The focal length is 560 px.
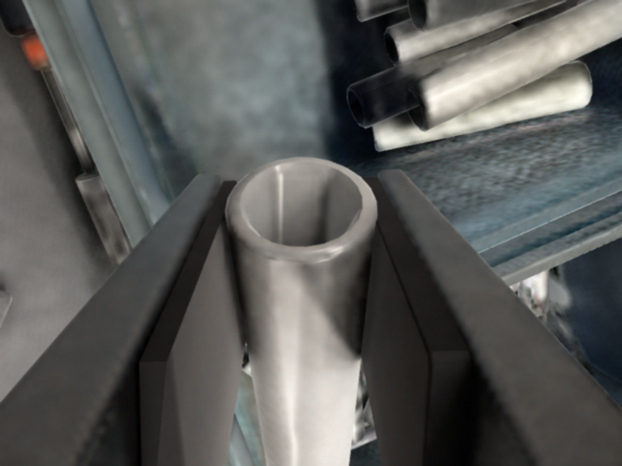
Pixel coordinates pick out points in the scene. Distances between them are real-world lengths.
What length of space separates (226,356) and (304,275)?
0.64 inches

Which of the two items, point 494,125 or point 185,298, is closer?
point 185,298

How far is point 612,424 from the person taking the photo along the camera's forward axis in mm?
32

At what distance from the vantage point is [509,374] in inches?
1.46

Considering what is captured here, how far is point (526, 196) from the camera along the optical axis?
0.17 meters

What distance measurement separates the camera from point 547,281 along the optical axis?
26.9cm

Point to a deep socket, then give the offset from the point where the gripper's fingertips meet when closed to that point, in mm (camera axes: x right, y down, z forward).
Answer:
(326, 227), offset (4, -5, -12)

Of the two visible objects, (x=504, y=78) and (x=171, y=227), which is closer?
(x=171, y=227)

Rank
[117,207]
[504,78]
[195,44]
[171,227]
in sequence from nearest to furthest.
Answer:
[171,227], [117,207], [504,78], [195,44]

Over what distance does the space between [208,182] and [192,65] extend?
0.447 feet

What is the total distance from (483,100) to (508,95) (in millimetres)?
16

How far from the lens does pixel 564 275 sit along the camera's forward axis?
27.4 cm

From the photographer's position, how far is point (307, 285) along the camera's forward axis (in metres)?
0.07

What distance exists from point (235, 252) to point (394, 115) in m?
0.13

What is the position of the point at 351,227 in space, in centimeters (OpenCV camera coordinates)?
(0.5, -0.1, 6.6)

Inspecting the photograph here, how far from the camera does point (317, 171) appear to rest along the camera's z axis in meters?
0.07

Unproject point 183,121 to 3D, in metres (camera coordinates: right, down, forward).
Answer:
(-0.048, -0.042, 0.210)

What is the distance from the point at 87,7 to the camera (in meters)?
0.19
